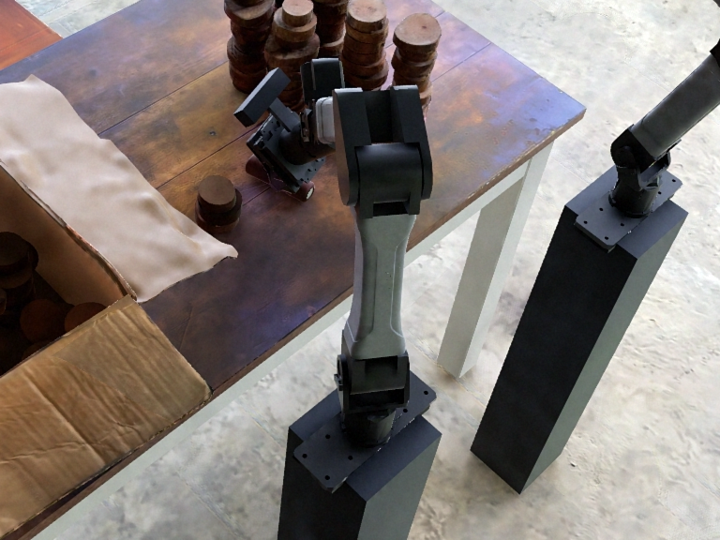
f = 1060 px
How far from the camera would you say the wooden disc at pixel (203,224) is? A rough figure will do. Say it as you would aloud. -> One hundred fifty-two centimetres
how far away is pixel (402,49) from the camera in this shot
A rough figure will do. Say it as you would aloud. -> One hundred fifty-five centimetres
Pixel (395,34) from the wooden disc at pixel (203,224), distance? A rough figure will do. Say it as you would aloud. -> Thirty-nine centimetres
Estimate the distance between the camera and pixel (372,50). A rough figure will do. Say it as you would aloud. -> One hundred fifty-nine centimetres
Between pixel (372,50) and pixel (397,241), what's the distance? A rough figure will do. Say it as you would aloud. -> Fifty-four centimetres
I'm wondering how far pixel (576,270) is from pixel (3,110). A rough figure will do. Say it as you would aloud. -> Eighty-nine centimetres
